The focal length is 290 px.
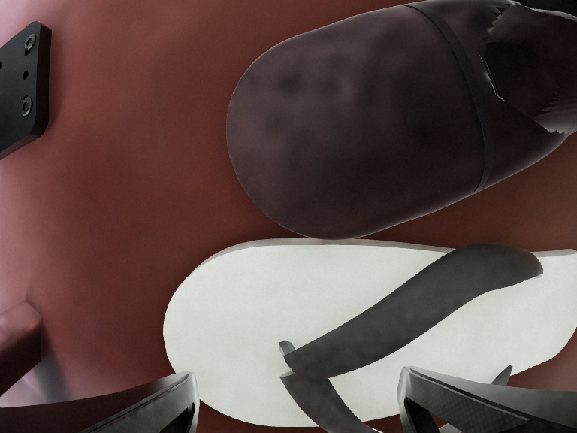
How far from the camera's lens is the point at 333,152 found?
0.074 meters

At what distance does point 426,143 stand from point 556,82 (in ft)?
0.369

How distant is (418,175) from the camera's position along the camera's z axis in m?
0.070

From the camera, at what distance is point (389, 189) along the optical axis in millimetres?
74

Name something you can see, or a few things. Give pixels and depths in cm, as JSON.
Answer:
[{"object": "dark clog", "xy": [355, 145], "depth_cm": 7.2}]

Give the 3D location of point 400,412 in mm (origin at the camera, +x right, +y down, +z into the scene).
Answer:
(38, 67, 76)

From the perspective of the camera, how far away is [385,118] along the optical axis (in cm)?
6.8

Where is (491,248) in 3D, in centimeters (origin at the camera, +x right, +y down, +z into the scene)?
(7.5, 1.2, 8.6)

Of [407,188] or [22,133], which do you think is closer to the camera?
[407,188]

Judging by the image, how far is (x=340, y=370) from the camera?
0.086 meters

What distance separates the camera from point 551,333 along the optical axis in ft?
0.376

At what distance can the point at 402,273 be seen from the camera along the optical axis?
0.351 ft

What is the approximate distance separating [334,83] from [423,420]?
0.104 metres

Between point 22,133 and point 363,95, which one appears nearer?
point 363,95

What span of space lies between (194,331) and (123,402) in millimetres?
67

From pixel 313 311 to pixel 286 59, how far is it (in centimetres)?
9.1

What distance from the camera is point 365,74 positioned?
0.067m

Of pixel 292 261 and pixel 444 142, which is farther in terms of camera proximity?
pixel 292 261
